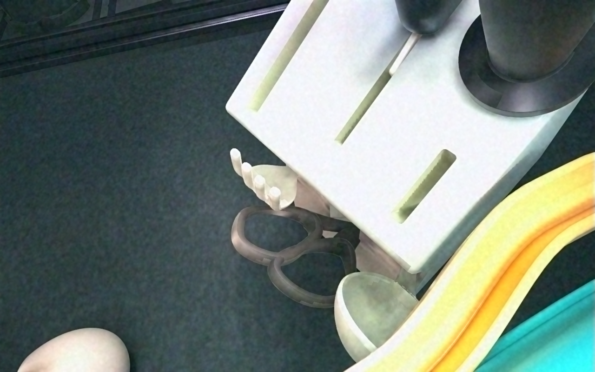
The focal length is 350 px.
nearest pick (the white prongs @ (268, 179), pixel (314, 359))	the white prongs @ (268, 179)
the scissors @ (314, 226) distance from viewpoint	13 cm
greater camera distance (pixel (289, 8), pixel (581, 107))	pixel (581, 107)
depth reading for pixel (234, 339)	17 cm
pixel (353, 235) depth value	14 cm
